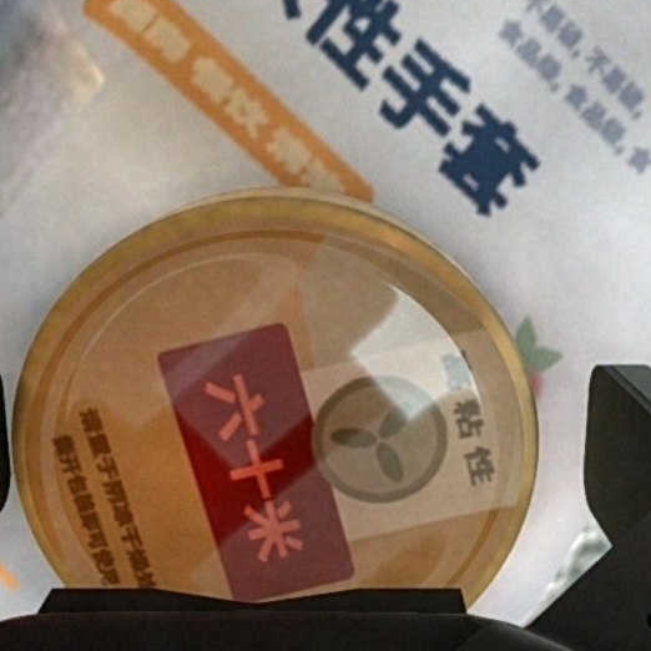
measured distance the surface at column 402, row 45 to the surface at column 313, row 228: 0.04 m
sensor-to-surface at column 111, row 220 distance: 0.14 m
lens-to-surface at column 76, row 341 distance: 0.12 m
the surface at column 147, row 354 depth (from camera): 0.12 m
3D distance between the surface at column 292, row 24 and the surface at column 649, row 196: 0.06 m
